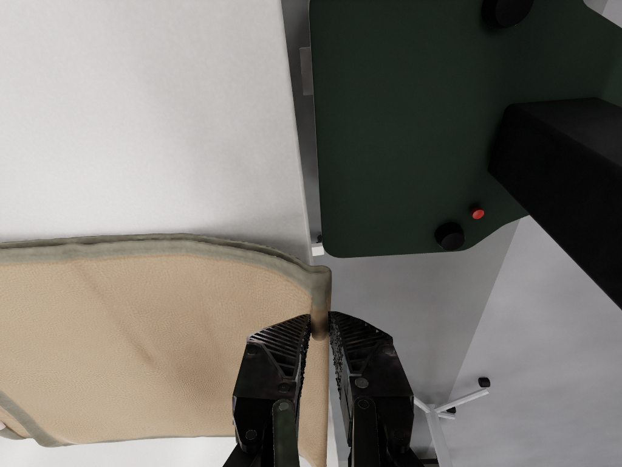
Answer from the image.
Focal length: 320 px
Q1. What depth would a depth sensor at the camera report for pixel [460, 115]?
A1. 63.0 cm.

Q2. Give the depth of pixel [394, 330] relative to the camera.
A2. 161.5 cm.

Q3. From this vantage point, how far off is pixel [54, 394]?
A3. 34.4 cm.

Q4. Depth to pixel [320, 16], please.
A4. 52.7 cm.

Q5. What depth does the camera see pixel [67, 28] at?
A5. 14.9 cm.

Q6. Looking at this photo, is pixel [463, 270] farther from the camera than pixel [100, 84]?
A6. Yes.

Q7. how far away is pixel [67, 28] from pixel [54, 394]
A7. 36.9 cm.

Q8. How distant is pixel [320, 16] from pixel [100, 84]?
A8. 47.5 cm.

